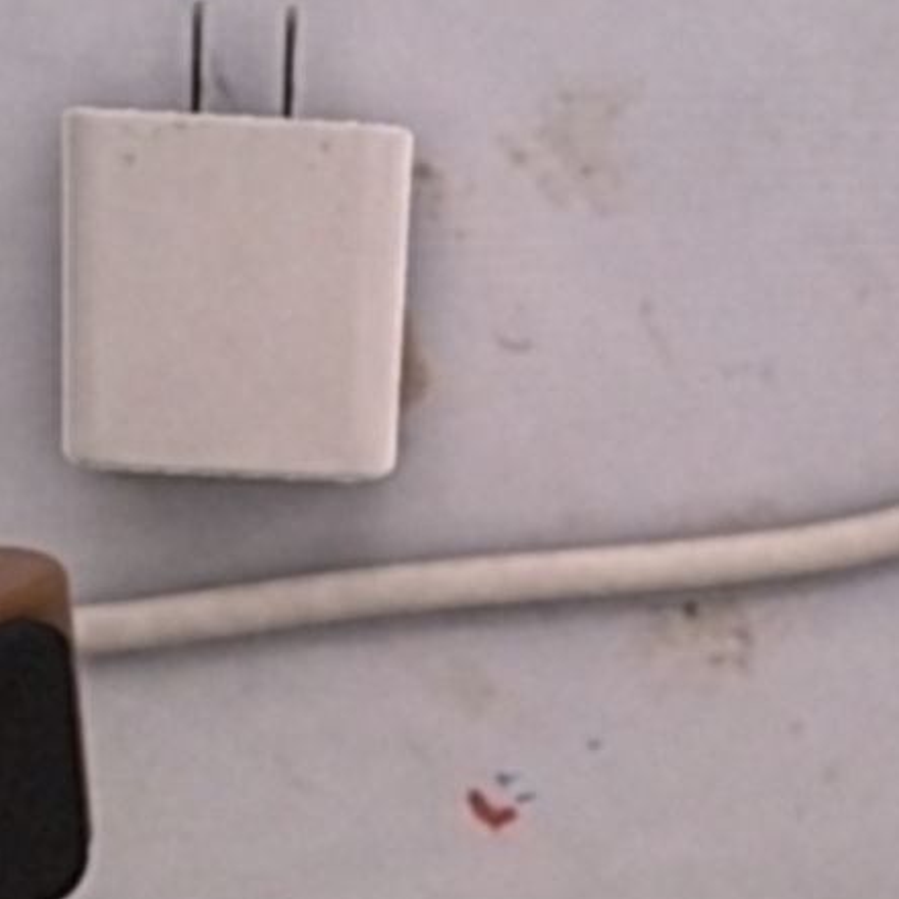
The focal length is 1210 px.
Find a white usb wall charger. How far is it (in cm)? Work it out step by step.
Position in the image: (180, 369)
Edge pixels: (63, 230), (405, 248)
Size in pixels = √((405 − 63)² + (248 − 230)²) = 342 px
Physical size ≈ 4.6 cm
Distance from the camera = focal length × physical size / size in pixels = 1210 × 4.6 / 342 = 16.3 cm
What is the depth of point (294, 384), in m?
0.165
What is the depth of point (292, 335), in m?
0.164
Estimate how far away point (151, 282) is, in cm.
16.2
